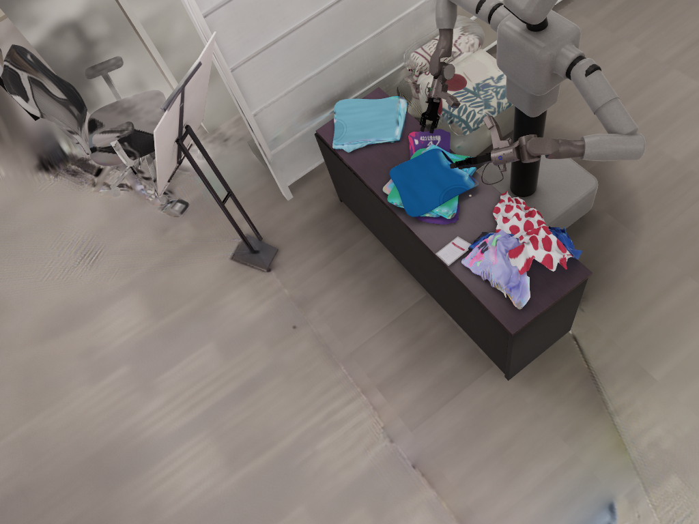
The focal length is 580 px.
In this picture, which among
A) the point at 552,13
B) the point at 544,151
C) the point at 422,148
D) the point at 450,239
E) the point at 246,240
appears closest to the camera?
the point at 544,151

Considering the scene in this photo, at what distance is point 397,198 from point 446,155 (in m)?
0.306

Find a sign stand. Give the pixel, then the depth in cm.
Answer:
(177, 129), 241.4 cm

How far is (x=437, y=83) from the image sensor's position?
2.503 metres

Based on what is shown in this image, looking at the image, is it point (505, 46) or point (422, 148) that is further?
point (422, 148)

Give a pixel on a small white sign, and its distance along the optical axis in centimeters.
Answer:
(460, 245), 238.3 centimeters

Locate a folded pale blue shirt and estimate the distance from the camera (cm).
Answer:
(380, 117), 279.4 cm

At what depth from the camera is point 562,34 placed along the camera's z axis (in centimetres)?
197.9

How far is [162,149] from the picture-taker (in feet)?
7.656

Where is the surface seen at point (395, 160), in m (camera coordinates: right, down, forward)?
(0.213, -0.469, 2.667)

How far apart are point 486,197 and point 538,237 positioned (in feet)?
1.137

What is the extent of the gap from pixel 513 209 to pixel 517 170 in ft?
1.197

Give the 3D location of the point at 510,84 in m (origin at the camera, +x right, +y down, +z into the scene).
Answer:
(0.631, -0.697, 2.261)

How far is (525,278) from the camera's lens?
2187 millimetres

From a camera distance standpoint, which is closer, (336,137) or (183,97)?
(183,97)

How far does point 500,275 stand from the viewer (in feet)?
7.340

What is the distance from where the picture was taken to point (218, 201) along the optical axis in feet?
9.388

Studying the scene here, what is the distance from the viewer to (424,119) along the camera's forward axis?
2.558m

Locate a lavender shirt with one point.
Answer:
[492, 254]

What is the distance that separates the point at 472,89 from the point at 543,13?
1135mm

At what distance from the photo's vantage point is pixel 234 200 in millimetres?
2983
